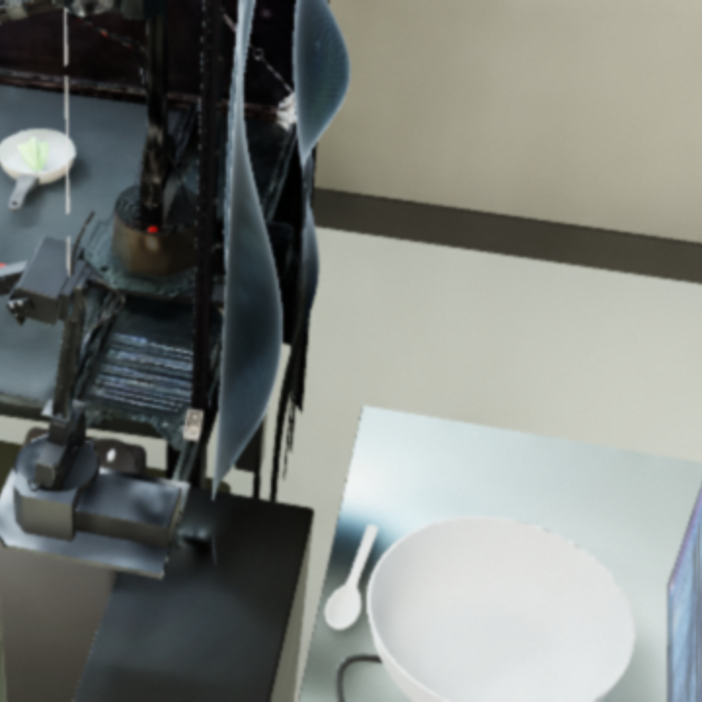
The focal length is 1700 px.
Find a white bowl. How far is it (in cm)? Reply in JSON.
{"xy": [472, 609], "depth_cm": 169.0}
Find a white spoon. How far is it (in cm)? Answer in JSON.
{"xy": [348, 597], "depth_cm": 170.1}
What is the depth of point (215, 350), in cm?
229.1
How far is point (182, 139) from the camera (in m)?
2.689
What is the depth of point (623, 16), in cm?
331.7
